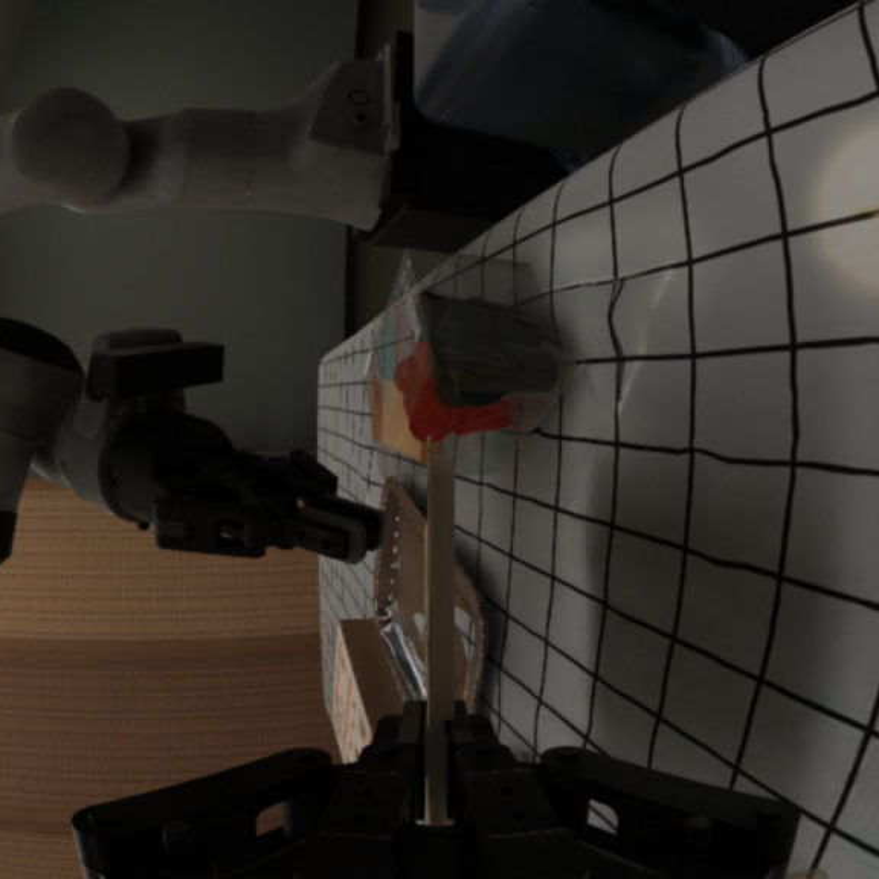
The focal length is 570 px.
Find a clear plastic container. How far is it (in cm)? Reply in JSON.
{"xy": [518, 333], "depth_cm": 27.0}
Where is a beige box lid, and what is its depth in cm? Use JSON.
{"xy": [443, 534], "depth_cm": 14.2}
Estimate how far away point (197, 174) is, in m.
0.491
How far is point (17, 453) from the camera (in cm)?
30.1
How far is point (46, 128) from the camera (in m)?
0.362
